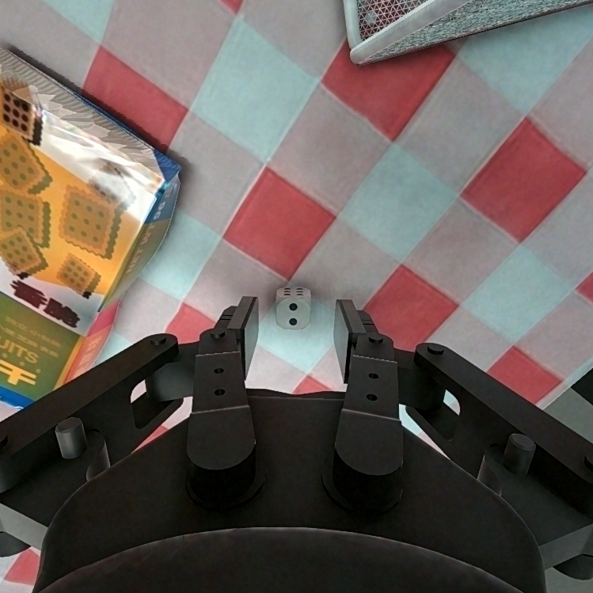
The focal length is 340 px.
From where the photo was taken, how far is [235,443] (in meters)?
0.060

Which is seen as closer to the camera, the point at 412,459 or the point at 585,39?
the point at 412,459

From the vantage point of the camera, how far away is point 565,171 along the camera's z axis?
155 millimetres

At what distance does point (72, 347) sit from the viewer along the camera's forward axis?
16.4 centimetres

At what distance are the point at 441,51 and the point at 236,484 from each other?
6.77 inches

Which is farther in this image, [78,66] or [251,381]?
[251,381]

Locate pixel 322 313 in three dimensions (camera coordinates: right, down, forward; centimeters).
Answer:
(1.4, 0.9, 18.2)

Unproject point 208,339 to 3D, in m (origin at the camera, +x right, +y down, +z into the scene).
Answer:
(-0.029, 0.014, 0.112)

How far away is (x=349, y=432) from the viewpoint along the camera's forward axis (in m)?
0.064

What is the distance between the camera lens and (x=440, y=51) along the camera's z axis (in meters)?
0.140

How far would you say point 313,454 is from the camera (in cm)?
6.9

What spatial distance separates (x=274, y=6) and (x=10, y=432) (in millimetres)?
163

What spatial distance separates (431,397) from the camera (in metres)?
0.109

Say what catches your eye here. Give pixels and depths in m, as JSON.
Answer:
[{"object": "small white die", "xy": [294, 298], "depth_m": 0.160}, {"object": "wire mesh holder", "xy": [389, 38], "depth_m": 0.116}]

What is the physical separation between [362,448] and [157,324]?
0.500ft

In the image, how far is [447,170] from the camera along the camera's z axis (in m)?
0.156

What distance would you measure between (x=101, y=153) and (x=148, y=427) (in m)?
0.106
